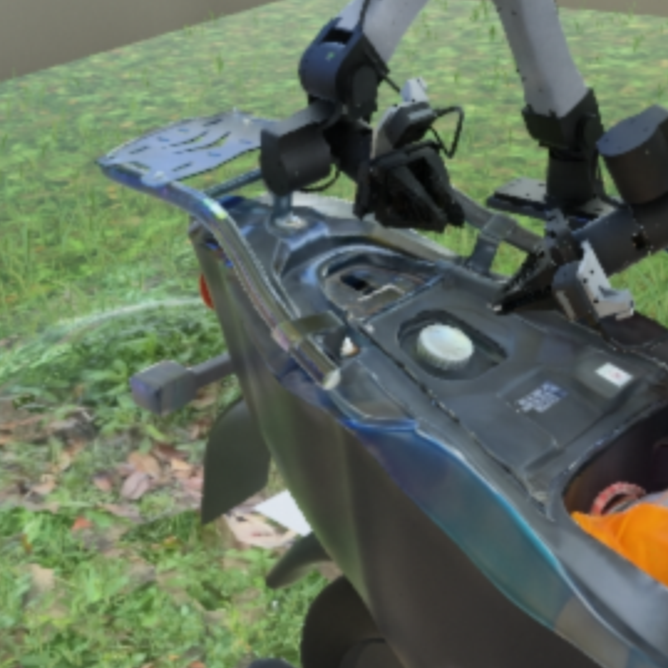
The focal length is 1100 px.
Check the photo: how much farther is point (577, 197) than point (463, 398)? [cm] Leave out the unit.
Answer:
34.7
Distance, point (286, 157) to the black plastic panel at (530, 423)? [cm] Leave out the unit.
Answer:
38.0
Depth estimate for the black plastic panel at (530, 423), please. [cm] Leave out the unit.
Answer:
114.3
